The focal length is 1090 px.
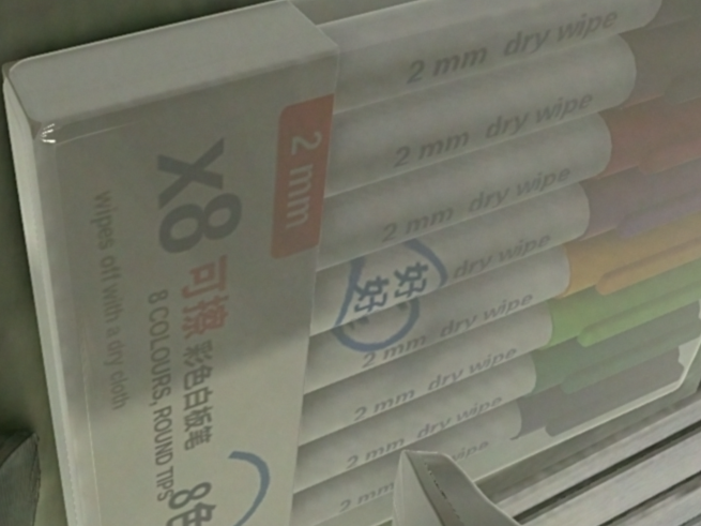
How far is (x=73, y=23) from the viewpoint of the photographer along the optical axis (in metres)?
0.105

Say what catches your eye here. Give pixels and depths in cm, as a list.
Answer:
- flat rectangular pack (282,305): 12.7 cm

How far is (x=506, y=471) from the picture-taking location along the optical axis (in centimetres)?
22.9

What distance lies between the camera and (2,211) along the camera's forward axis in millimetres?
116

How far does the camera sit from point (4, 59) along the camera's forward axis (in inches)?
4.07

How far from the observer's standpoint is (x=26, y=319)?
12.9 centimetres

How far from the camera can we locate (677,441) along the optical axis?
0.882 feet
